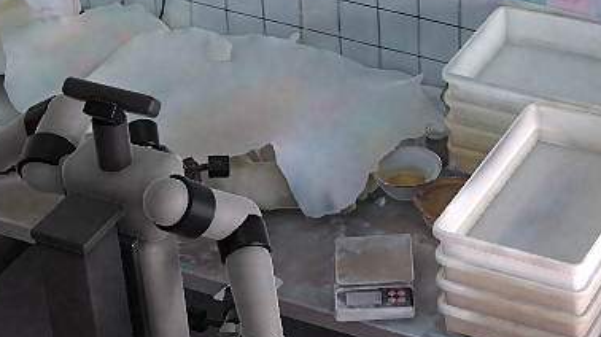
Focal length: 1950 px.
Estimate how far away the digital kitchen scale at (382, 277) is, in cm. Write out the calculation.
Real span ≈ 15.2 cm
Edge pixels: (333, 279), (413, 276)
Apparent span = √((413 - 333)² + (279 - 276)²) = 80 px
Depth = focal length · real span / apparent span = 1950 · 15.2 / 80 = 370.5 cm
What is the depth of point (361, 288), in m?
3.72
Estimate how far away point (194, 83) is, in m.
4.26
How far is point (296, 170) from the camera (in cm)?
394.3
